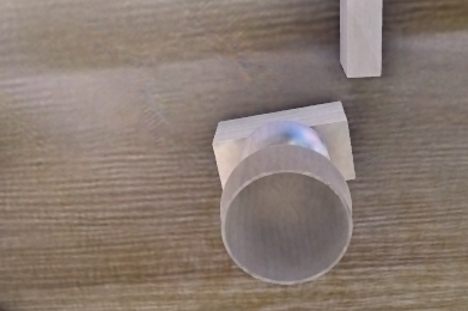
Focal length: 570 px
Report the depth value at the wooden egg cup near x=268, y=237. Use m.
Around 0.227 metres
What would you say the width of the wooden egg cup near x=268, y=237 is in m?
Around 0.047 metres
